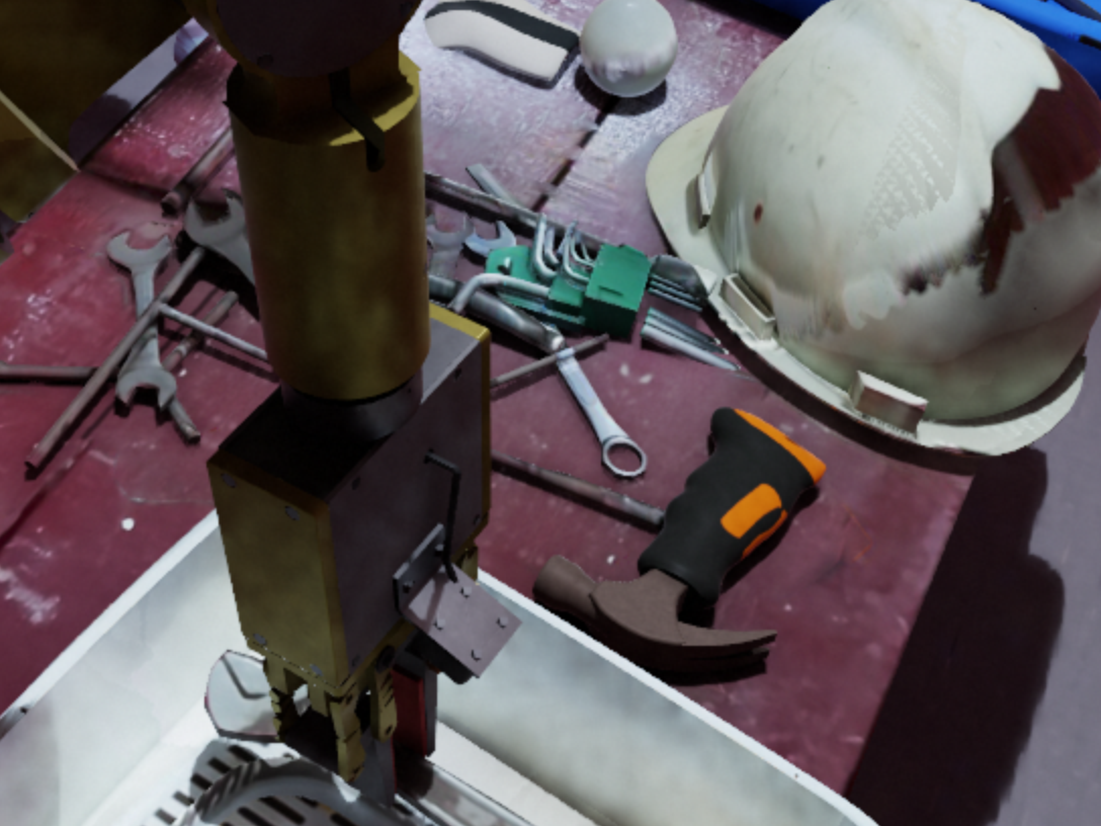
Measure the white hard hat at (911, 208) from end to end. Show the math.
True size ~ 24.7 cm
Opposite edges: (764, 60), (1082, 379)
Size in pixels = sqrt((1082 - 764)**2 + (379 - 60)**2) = 450 px
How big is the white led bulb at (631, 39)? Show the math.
True size ~ 5.9 cm
Opposite edges: (583, 66), (671, 18)
Size in pixels = sqrt((671 - 583)**2 + (66 - 18)**2) = 100 px
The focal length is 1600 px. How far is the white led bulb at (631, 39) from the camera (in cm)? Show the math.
Depth = focal length * true size / size in pixels = 1600 * 5.9 / 100 = 94.4 cm
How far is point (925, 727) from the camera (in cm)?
193.7
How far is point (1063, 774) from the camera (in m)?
1.922
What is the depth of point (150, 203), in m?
0.886
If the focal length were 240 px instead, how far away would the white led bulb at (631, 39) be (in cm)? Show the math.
Depth = focal length * true size / size in pixels = 240 * 5.9 / 100 = 14.2 cm
